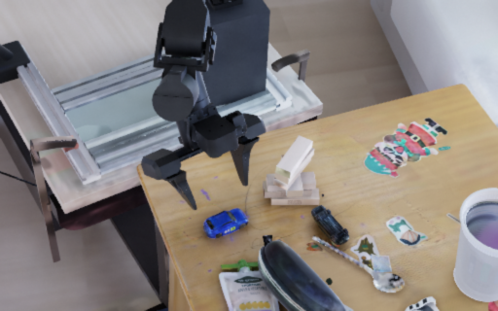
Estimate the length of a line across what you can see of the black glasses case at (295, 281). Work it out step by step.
Real span ≈ 6.7 cm
Edge pixels: (277, 300), (310, 267)
Span in pixels = √((310 - 277)² + (300 - 267)²) = 47 px
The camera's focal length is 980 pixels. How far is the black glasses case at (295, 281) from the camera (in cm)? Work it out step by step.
Depth = focal length × real span / span in pixels = 980 × 6.7 / 47 = 139.7 cm
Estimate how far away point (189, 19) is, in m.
1.381
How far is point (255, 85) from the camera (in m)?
2.008
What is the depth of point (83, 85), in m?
2.053
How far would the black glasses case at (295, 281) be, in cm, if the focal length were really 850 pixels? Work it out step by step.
Depth = focal length × real span / span in pixels = 850 × 6.7 / 47 = 121.2 cm
